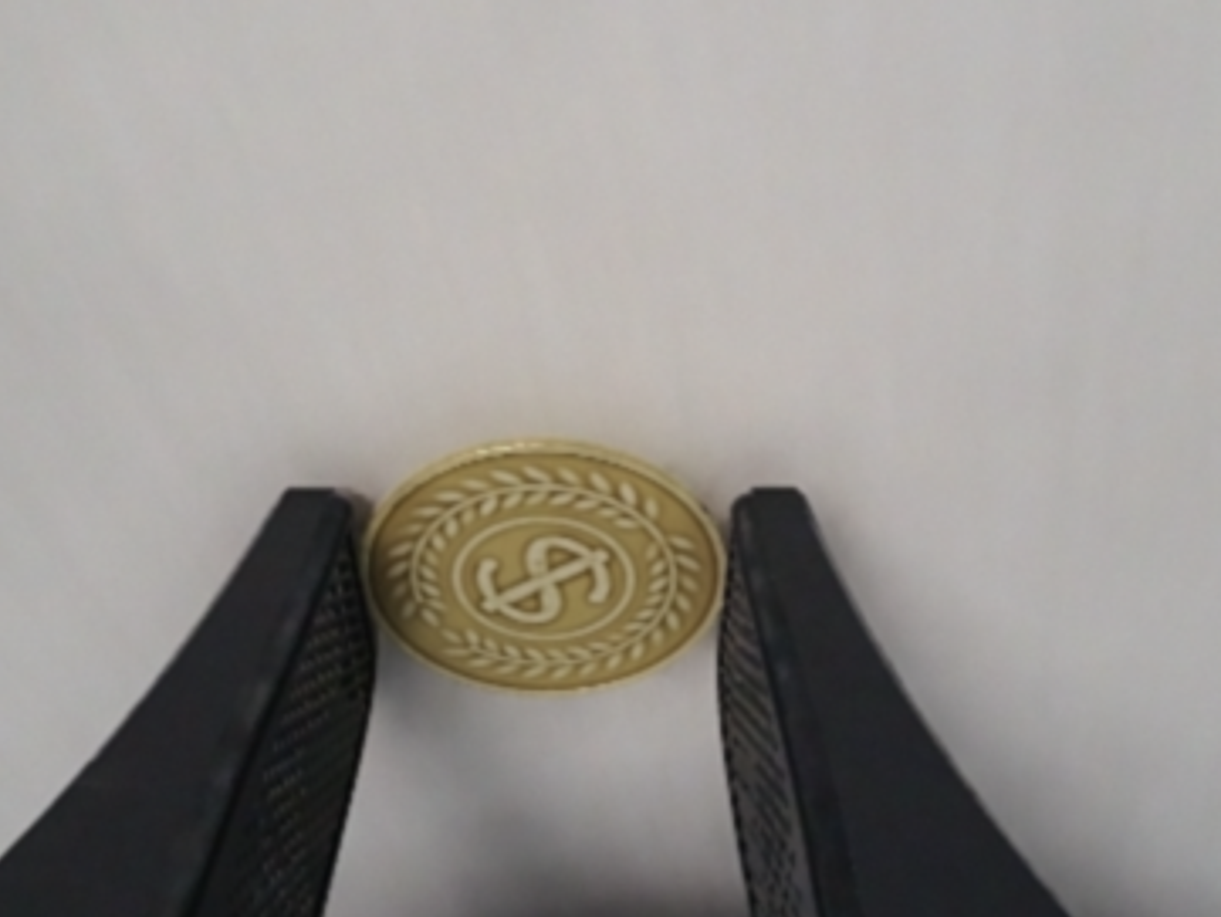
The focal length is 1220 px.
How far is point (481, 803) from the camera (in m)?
0.145
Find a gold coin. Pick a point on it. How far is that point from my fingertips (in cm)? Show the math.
Where the fingertips would meet: at (545, 574), depth ~ 11.6 cm
Gold coin: at (539, 614), depth ~ 11.6 cm
Ahead = object depth - fingertip depth = 11.6 - 11.6 = 0.0 cm
Right of the fingertips ~ -0.1 cm
Down from the fingertips ~ 0.4 cm
Straight-line distance = sqrt(ahead**2 + right**2 + down**2) = sqrt(0.0**2 + (-0.1)**2 + 0.4**2) = 0.4 cm
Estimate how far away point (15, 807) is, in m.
0.144
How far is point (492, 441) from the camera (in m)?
0.104
